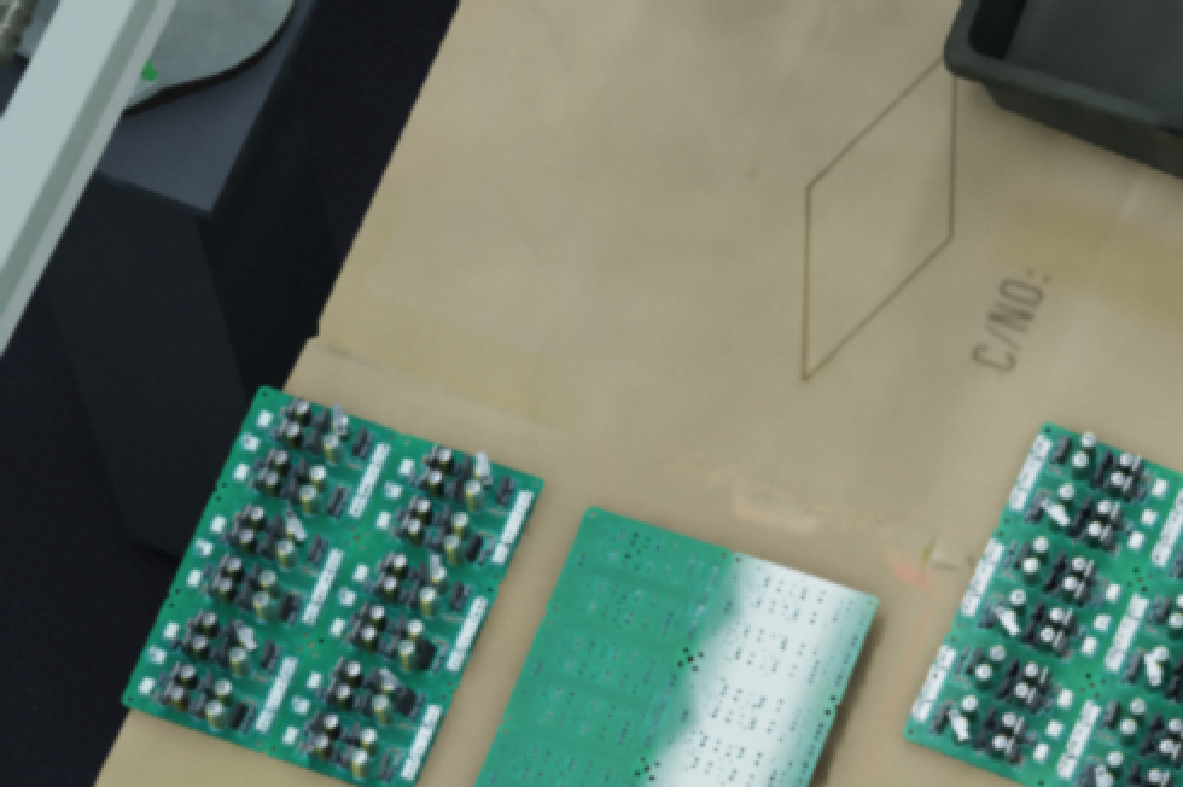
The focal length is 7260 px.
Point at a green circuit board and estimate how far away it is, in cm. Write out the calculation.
Position in the image: (298, 471)
Edges: (265, 750), (400, 432)
Size in pixels = √((400 - 265)² + (750 - 432)²) = 345 px
Physical size ≈ 20.5 cm
Distance = focal length · physical size / size in pixels = 7260 · 20.5 / 345 = 431.4 cm
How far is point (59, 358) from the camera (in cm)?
499.9
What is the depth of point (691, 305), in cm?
418.0
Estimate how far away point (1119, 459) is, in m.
4.11
